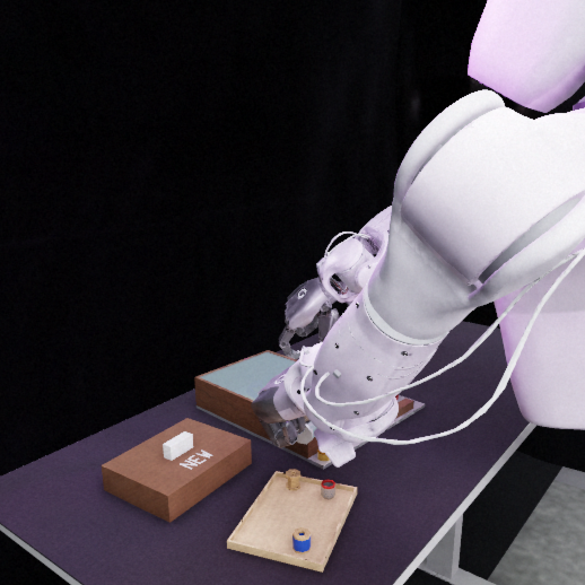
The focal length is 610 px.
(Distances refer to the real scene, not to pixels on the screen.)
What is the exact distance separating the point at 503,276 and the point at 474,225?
3.6cm

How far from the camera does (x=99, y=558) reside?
72.7cm

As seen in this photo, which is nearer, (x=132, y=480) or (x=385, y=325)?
(x=385, y=325)

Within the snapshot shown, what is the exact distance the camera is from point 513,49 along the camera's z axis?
761 millimetres

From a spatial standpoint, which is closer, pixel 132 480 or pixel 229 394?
pixel 132 480

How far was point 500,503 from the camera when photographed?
201.8 cm

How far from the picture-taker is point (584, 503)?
2021 mm

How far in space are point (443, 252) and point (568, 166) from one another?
0.092 m

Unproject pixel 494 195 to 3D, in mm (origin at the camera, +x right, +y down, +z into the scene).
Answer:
(123, -59, 374)

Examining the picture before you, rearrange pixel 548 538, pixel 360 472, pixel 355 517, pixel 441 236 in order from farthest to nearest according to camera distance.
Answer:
pixel 548 538
pixel 360 472
pixel 355 517
pixel 441 236

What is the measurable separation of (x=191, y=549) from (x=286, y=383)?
9.71 inches

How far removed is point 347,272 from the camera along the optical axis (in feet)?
3.717

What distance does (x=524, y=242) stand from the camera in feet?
1.212

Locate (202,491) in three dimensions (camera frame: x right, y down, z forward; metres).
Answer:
(-0.126, 0.280, 0.842)

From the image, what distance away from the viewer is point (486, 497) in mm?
2050

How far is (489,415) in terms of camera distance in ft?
3.583

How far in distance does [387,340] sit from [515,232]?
0.163 metres
